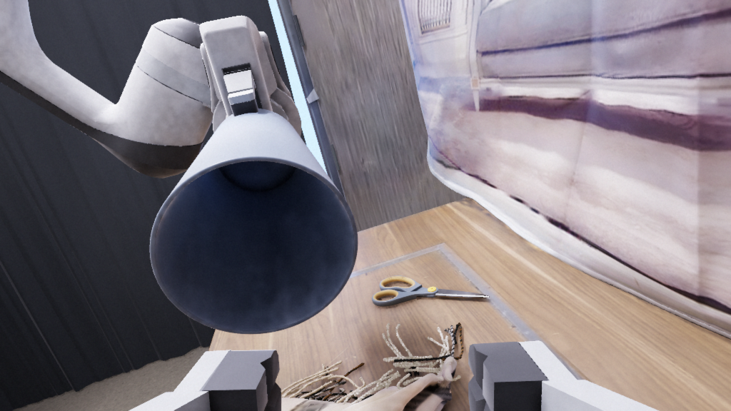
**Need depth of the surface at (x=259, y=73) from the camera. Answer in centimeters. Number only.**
32.2

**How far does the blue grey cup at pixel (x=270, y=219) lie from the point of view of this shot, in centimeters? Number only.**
29.4

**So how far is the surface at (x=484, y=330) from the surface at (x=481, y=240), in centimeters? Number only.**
27.6

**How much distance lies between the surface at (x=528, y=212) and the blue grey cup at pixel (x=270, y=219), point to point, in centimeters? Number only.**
61.9

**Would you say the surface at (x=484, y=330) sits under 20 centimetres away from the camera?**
No

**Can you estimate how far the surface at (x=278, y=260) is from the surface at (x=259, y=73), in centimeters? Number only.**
16.2

